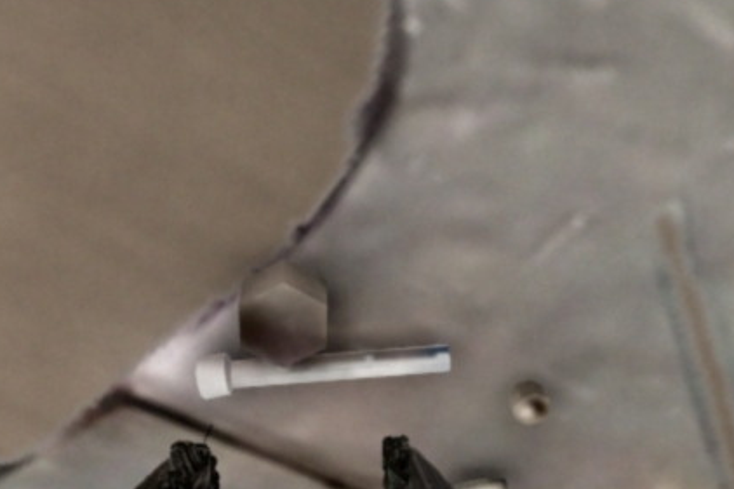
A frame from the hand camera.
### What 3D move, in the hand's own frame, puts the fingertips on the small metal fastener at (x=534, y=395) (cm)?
Right 4.6 cm, down 1.8 cm, forward 4.0 cm

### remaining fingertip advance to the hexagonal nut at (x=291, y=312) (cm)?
3.5 cm

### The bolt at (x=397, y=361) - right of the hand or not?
Yep

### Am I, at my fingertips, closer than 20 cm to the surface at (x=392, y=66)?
Yep

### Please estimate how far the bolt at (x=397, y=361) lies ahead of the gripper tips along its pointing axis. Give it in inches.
1.6 in

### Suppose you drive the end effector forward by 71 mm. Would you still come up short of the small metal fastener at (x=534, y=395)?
Nope

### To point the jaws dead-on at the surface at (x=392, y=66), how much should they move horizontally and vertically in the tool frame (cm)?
Right 1.6 cm, up 4.6 cm

